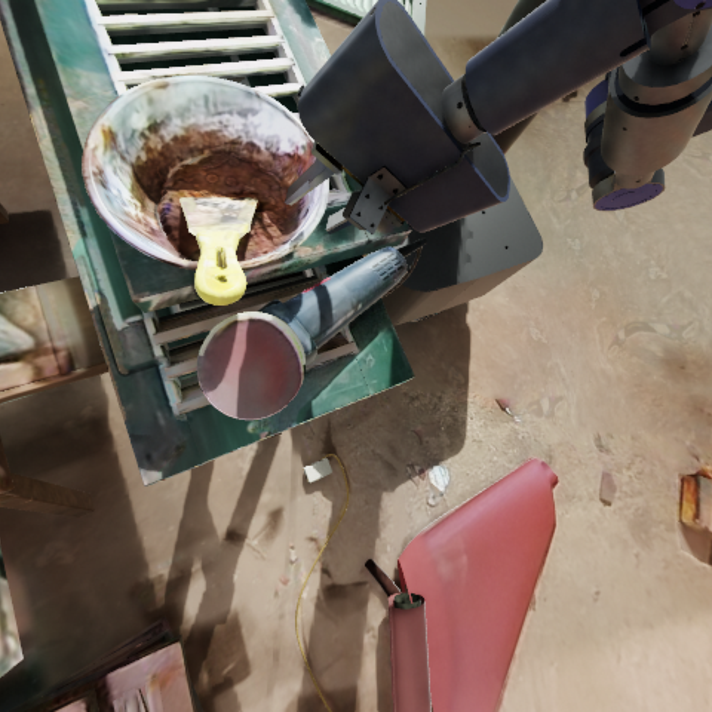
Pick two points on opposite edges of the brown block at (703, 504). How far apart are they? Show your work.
True size ≈ 24.1 cm
Opposite edges: (700, 534), (706, 477)
Size in the image = √((706 − 700)² + (534 − 477)²) = 57 px
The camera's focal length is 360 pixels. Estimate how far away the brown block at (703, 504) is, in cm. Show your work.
Depth = focal length × true size ÷ size in the image = 360 × 24.1 ÷ 57 = 152.2 cm
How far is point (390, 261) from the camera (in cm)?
44.6
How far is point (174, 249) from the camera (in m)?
0.38
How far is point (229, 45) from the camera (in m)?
0.47
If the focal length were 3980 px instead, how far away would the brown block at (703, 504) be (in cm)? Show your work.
Depth = focal length × true size ÷ size in the image = 3980 × 24.1 ÷ 57 = 1682.8 cm
